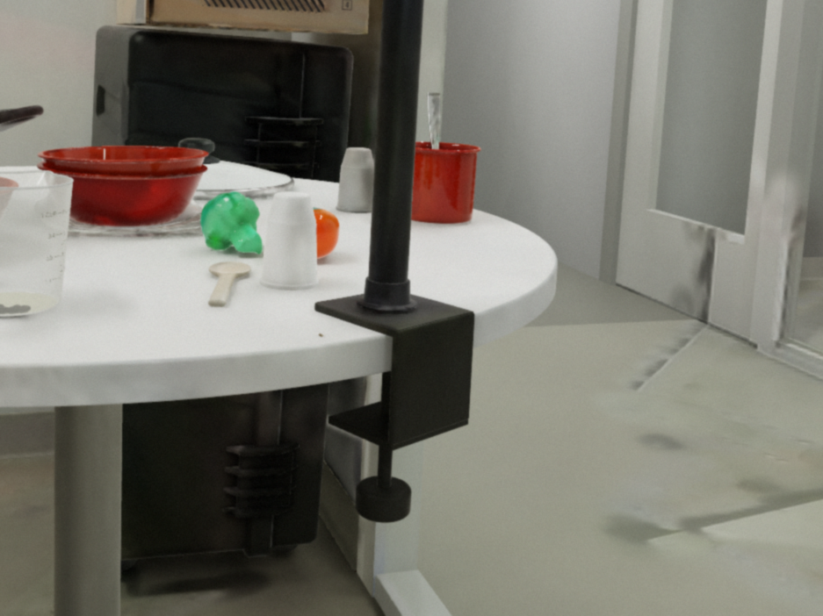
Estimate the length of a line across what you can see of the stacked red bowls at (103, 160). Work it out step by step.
Actual size ~ 14.9 cm
Opposite edges: (42, 160), (203, 160)
Apparent size = 203 - 42 = 161 px
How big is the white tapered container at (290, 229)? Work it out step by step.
Actual size ~ 7.5 cm
Opposite edges: (288, 191), (288, 290)
Apparent size = 290 - 191 = 99 px
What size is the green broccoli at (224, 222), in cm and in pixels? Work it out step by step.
Actual size ~ 4.9 cm
Opposite edges: (200, 222), (256, 222)
Apparent size = 256 - 200 = 56 px
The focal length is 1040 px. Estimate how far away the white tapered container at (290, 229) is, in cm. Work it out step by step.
Depth = focal length * actual size / apparent size = 1040 * 7.5 / 99 = 78.8 cm
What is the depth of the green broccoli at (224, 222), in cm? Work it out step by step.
Depth = focal length * actual size / apparent size = 1040 * 4.9 / 56 = 91.0 cm
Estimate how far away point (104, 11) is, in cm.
219.3
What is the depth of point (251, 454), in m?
1.704
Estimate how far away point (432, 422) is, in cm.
70.5
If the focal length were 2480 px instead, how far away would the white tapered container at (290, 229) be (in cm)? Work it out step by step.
Depth = focal length * actual size / apparent size = 2480 * 7.5 / 99 = 187.9 cm
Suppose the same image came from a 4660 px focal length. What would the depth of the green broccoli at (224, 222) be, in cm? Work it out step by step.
Depth = focal length * actual size / apparent size = 4660 * 4.9 / 56 = 407.8 cm
